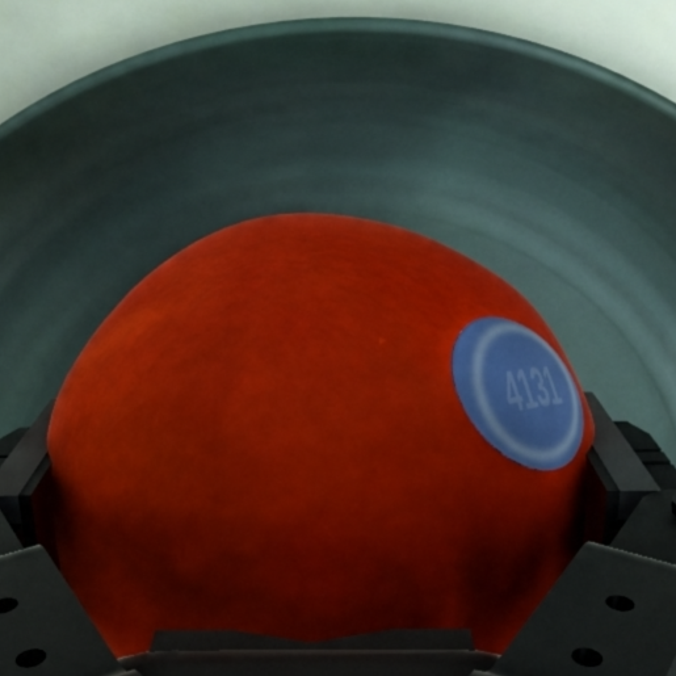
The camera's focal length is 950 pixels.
Is the surface at column 597, row 30 in excess of 15 centimetres from the lens? Answer yes or no.

Yes.

Can you tell how much farther the camera is from the surface at column 353, row 87 than from the surface at column 236, row 439? Tell me briefly.

Something like 8.6 centimetres.

Depth of the surface at column 72, row 108 from the viewer? Answer in a sentence.

It's about 17.6 centimetres away.

What distance separates the surface at column 147, row 315 from the camera? Answer in a sentence.

It's roughly 12.5 centimetres from the lens.

How far into the scene is the surface at column 142, row 583, counting from the camera? Answer in a sentence.

It's roughly 11.6 centimetres from the lens.

What's the 3D distance the surface at column 72, row 108 to the surface at column 142, row 583? Answer in a sentence.

The distance is about 9.8 centimetres.

What's the depth to the surface at column 433, row 553? Tell me briefly.

11.1 centimetres or so.

